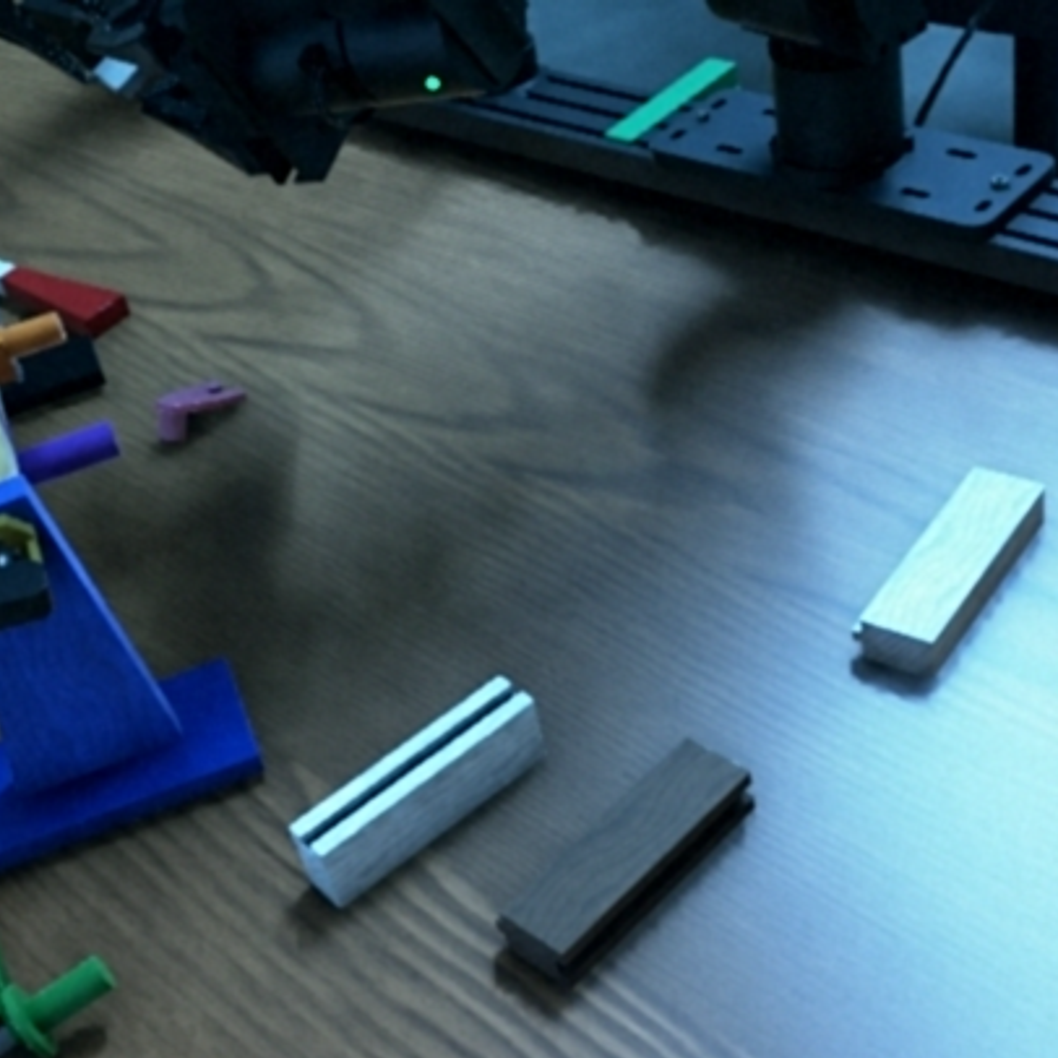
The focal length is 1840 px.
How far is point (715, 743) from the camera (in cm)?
69.5
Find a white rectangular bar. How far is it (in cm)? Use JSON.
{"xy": [981, 530], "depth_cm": 72.5}
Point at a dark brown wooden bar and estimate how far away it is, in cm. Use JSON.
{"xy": [561, 944], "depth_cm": 61.3}
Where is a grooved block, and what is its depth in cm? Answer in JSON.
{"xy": [504, 723], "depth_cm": 68.2}
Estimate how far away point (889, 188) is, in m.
0.878
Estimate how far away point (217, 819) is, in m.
0.714
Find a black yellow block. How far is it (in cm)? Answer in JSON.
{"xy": [9, 608], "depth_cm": 62.5}
